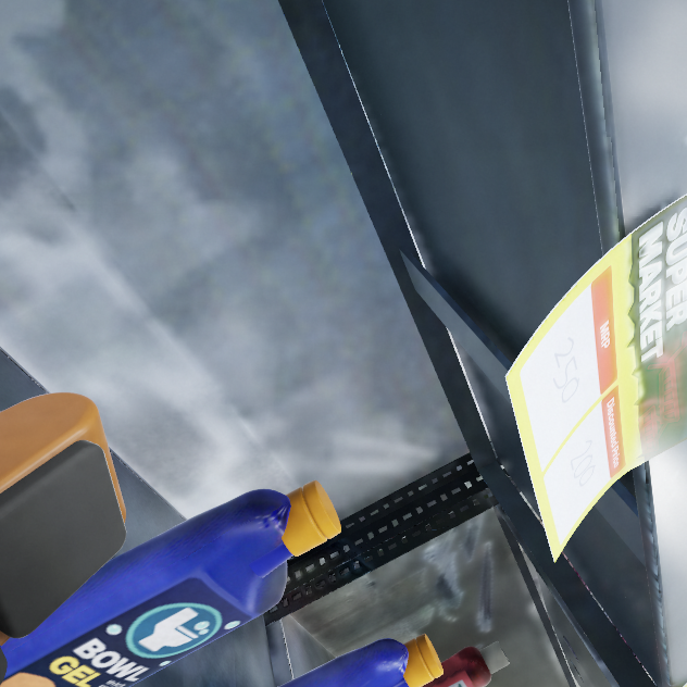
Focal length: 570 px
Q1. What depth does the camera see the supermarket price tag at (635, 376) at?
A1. 0.176 meters.

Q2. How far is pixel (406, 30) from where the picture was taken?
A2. 0.306 meters.

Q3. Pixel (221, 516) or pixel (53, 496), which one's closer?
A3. Pixel (53, 496).

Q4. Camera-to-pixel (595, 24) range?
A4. 0.116 meters.

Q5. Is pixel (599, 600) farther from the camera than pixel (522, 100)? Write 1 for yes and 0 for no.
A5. 1

